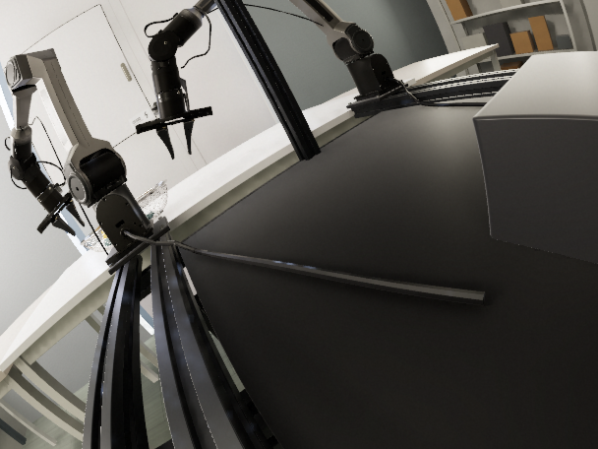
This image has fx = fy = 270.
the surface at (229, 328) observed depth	6.7 in
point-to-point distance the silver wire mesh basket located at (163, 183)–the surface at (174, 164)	42.2 in
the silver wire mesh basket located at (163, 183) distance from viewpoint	21.8 in
